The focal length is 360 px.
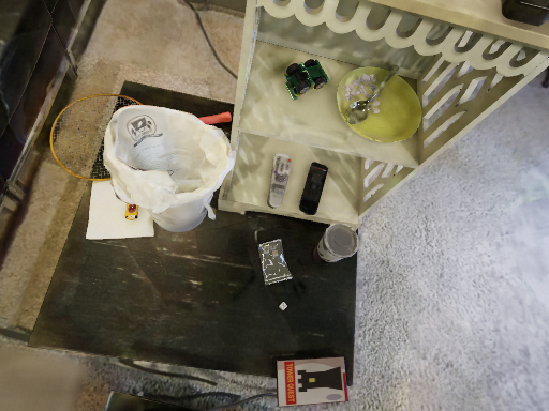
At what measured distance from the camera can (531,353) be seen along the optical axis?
1.44 meters

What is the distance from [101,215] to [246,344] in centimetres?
51.6

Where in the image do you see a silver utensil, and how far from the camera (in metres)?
(358, 110), 0.731 metres

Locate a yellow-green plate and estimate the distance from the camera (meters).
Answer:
(403,116), 0.751 meters

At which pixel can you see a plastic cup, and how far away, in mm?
[345,238], 897 mm

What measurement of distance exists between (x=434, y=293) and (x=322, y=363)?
0.77 m

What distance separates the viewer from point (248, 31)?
46.9 cm

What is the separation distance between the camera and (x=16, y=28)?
1.13 meters

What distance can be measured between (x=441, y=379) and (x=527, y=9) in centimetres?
134.7

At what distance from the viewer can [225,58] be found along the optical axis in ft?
5.68

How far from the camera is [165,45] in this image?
169.3 centimetres

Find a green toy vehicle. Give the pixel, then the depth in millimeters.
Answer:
(296,85), 697 millimeters

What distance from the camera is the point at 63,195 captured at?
1361mm

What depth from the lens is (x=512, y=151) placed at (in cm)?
182.8

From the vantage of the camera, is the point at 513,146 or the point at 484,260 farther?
the point at 513,146

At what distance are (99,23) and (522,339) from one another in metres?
2.33

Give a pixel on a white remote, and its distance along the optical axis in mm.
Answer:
(276,194), 958 mm

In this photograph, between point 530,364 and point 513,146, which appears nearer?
point 530,364

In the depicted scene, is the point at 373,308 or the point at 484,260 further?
the point at 484,260

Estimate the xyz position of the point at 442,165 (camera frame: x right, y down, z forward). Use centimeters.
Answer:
(81.3, -19.5, 172.3)

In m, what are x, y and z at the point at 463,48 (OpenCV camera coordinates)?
(0.243, -0.202, 0.457)

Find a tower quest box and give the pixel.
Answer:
(296,374)

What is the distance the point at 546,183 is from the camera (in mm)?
1787
